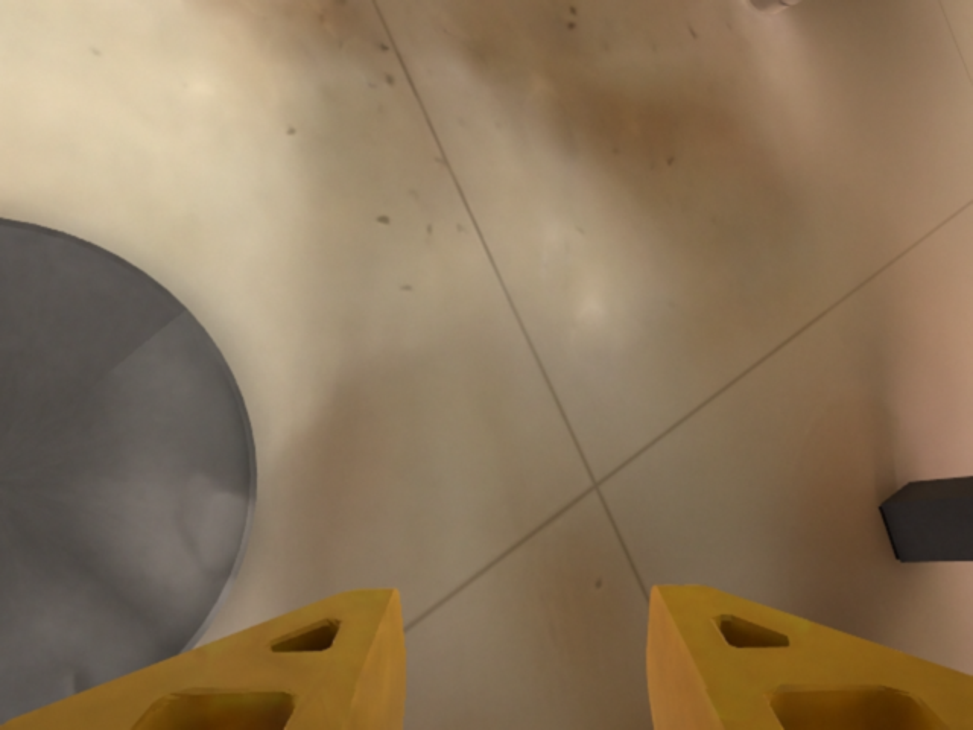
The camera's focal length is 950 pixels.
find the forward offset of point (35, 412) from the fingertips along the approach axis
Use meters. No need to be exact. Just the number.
0.21
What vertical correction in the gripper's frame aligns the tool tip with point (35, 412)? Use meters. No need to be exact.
0.12 down
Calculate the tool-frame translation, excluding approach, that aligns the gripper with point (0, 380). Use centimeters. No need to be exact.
17 to the left and 11 down
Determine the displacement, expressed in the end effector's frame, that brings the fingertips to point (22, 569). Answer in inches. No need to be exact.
6 to the left, 6 down and 7 forward
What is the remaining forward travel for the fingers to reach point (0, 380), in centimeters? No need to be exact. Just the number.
21
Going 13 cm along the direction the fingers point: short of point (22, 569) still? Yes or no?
yes
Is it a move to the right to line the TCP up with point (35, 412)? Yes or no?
no
